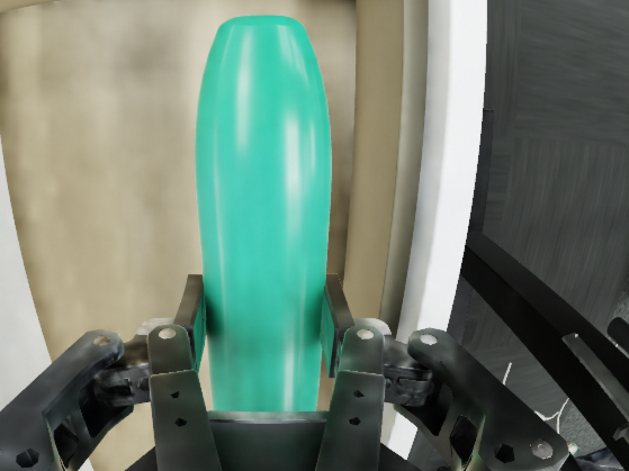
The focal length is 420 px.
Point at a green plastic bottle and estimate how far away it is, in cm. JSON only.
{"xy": [286, 193], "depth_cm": 12.9}
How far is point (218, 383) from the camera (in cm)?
15.8
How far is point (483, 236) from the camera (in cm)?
80.4
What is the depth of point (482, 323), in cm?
101.8
